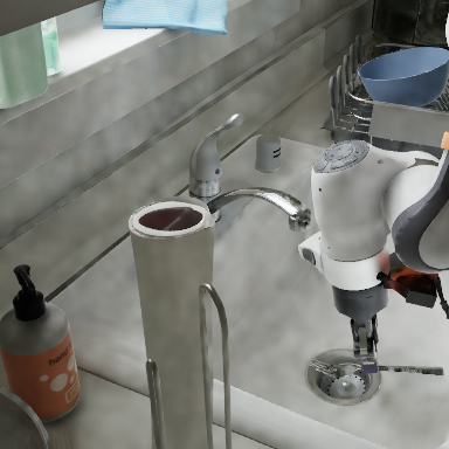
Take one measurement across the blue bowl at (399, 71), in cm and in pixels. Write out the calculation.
Actual span ≈ 15.5 cm
Edges: (360, 77), (448, 77)
Apparent span = 448 − 360 = 88 px
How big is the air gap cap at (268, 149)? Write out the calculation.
Actual span ≈ 6.3 cm
Edges: (268, 134), (268, 172)
Apparent span = 172 − 134 = 38 px
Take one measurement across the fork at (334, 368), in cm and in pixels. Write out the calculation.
Actual span ≈ 7.0 cm
Edges: (307, 364), (354, 372)
Apparent span = √((354 − 307)² + (372 − 364)²) = 48 px
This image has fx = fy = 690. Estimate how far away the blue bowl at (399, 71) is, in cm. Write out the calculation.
Depth = focal length × actual span ÷ apparent span = 690 × 15.5 ÷ 88 = 121.5 cm
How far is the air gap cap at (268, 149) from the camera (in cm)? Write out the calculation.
Depth = focal length × actual span ÷ apparent span = 690 × 6.3 ÷ 38 = 114.4 cm
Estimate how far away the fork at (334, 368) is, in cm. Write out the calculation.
Depth = focal length × actual span ÷ apparent span = 690 × 7.0 ÷ 48 = 100.6 cm
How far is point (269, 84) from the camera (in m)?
1.361
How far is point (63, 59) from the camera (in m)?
0.855
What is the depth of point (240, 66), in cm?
127.1
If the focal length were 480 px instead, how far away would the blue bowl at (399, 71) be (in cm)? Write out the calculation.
Depth = focal length × actual span ÷ apparent span = 480 × 15.5 ÷ 88 = 84.5 cm
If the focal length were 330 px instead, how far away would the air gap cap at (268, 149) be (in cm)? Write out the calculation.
Depth = focal length × actual span ÷ apparent span = 330 × 6.3 ÷ 38 = 54.7 cm
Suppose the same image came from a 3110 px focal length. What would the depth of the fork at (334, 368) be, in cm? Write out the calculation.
Depth = focal length × actual span ÷ apparent span = 3110 × 7.0 ÷ 48 = 453.5 cm
